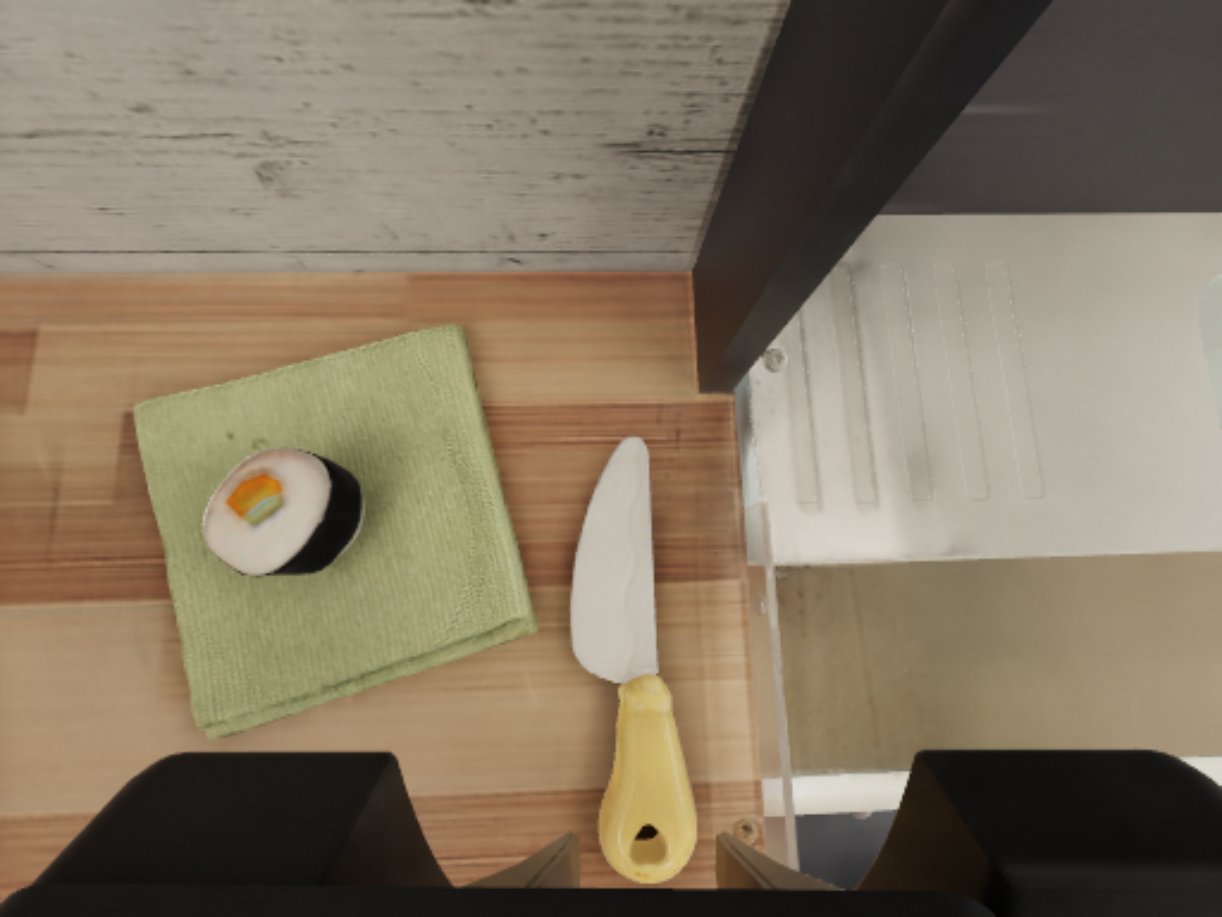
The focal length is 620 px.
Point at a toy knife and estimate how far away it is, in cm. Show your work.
Position in the image: (602, 617)
Opposite edges: (600, 477), (654, 883)
Size in the image = √((654 − 600)² + (883 − 477)²) = 410 px
Real size ≈ 11.4 cm
Depth = focal length × real size ÷ size in the image = 620 × 11.4 ÷ 410 = 17.2 cm
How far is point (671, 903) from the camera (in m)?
0.035
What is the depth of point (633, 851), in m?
0.174
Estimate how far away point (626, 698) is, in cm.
18.0
